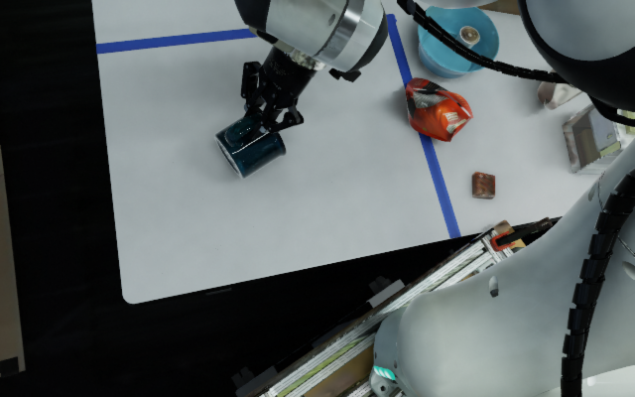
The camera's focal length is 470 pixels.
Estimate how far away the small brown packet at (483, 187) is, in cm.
95.8
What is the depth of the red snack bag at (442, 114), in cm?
91.2
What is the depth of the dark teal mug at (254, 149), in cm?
81.8
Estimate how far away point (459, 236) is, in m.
0.913
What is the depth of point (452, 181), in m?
0.948
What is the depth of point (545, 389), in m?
0.349
